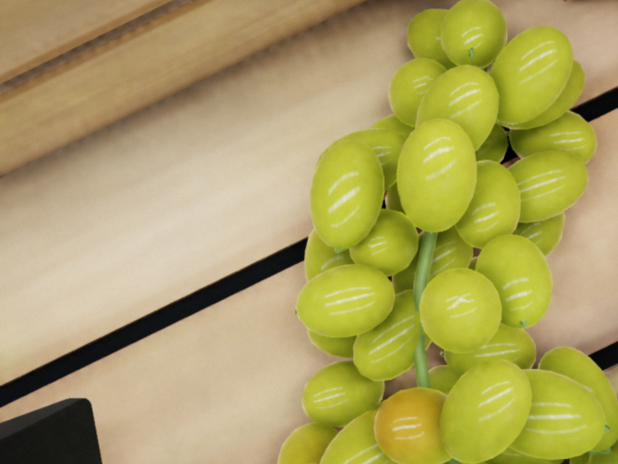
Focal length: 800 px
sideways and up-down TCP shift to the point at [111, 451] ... Left 96 mm / down 94 mm.
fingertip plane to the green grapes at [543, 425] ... 58 mm.
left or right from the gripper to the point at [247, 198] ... Left.
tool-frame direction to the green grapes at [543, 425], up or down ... Down.
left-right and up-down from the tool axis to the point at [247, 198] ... Left 53 mm / down 19 mm.
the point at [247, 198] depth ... 255 mm.
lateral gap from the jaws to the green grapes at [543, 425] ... Right 30 mm.
